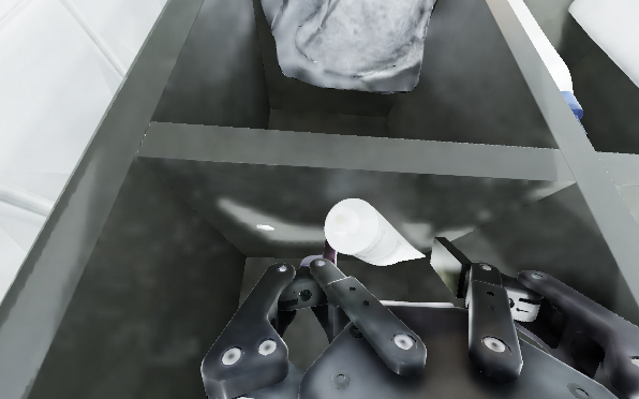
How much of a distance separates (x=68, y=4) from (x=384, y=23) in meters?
0.192

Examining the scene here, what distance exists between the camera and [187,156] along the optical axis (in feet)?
0.320

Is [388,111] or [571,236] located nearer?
[571,236]

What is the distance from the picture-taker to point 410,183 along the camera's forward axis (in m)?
0.108

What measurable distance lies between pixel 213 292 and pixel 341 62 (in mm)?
222

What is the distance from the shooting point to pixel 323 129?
36.4 centimetres

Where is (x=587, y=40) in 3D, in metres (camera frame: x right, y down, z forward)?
(0.316, -0.187, 0.264)

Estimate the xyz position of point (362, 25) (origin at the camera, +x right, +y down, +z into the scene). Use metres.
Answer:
(0.036, -0.142, 0.190)

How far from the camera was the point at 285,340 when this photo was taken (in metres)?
0.237

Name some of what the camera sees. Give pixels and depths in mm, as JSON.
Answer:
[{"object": "tube", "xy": [353, 225], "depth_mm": 108}]

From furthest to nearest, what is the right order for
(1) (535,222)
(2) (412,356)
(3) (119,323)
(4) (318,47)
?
(4) (318,47), (1) (535,222), (3) (119,323), (2) (412,356)

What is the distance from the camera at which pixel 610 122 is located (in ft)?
0.820

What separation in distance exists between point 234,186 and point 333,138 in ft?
0.179

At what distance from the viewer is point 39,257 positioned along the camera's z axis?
0.253 feet

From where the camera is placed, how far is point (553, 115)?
0.120 meters

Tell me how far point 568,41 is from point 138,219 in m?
0.452

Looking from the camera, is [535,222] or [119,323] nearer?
[119,323]

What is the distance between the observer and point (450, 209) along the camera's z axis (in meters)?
0.133
